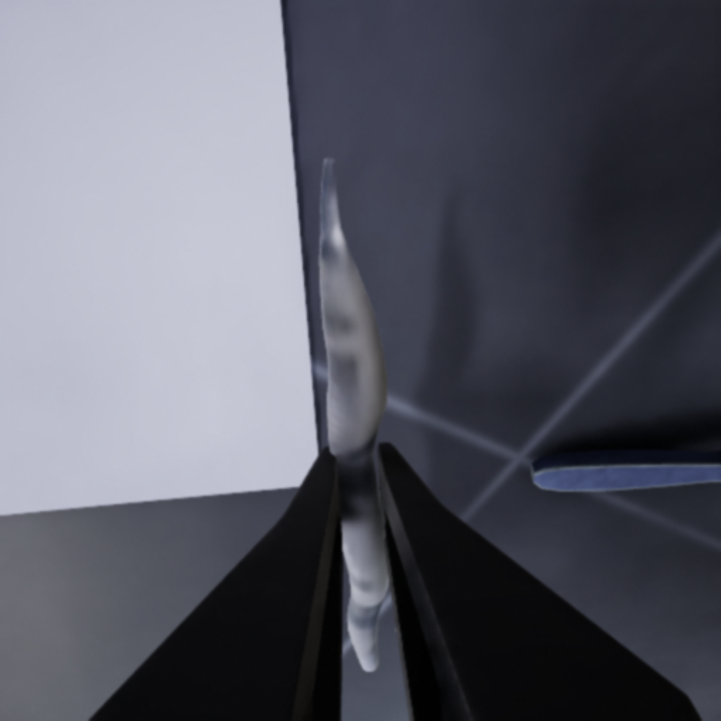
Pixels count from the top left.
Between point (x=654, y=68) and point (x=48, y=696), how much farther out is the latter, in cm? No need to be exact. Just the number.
13

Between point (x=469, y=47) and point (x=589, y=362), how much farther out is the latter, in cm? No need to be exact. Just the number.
5

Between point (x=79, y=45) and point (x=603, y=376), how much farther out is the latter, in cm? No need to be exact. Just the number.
6

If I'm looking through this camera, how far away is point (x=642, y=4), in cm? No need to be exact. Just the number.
11

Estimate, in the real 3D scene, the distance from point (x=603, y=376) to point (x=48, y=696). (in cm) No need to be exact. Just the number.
30

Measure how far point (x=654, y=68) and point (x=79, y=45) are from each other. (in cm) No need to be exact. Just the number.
13

